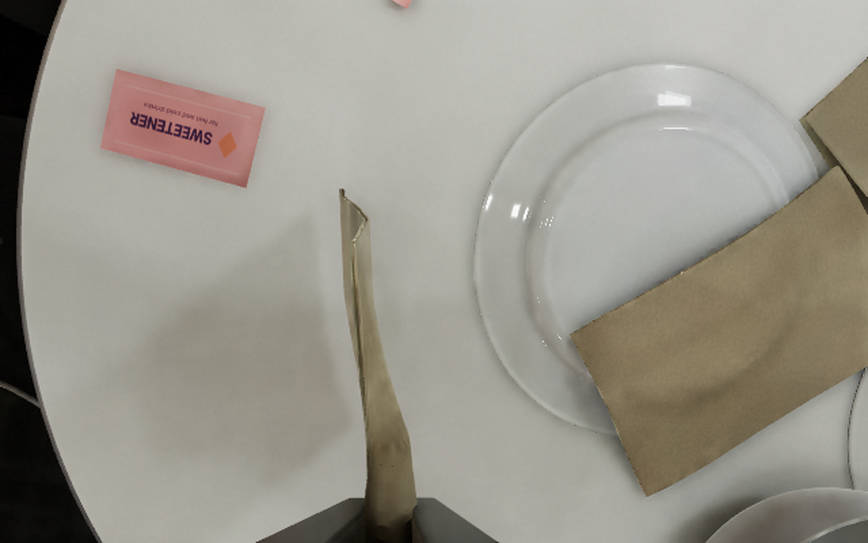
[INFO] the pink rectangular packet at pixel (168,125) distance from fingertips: 21.9 cm
